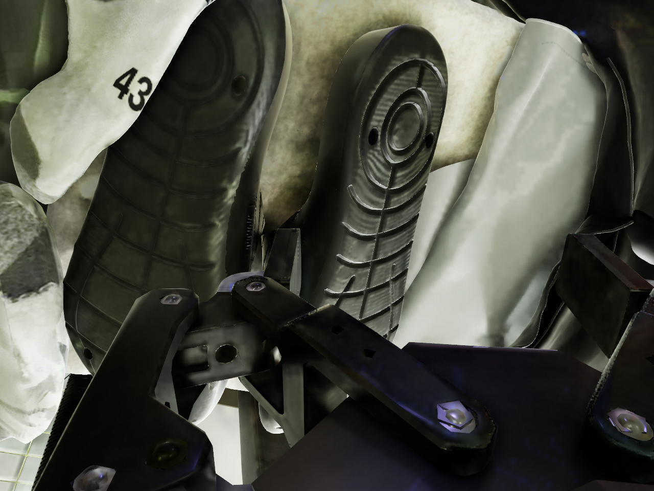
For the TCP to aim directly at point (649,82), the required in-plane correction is 19.0 centimetres right and 3.3 centimetres up.
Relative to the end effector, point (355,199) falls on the left.
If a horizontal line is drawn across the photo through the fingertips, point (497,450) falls below it.
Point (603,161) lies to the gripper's right.
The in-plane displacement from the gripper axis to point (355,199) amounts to 2.0 centimetres left and 2.4 centimetres down.
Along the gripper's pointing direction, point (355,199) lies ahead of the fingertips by 11.4 centimetres.
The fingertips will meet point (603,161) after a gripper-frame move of 16.1 centimetres right, 1.9 centimetres down and 19.0 centimetres forward.
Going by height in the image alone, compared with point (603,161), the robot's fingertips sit lower.
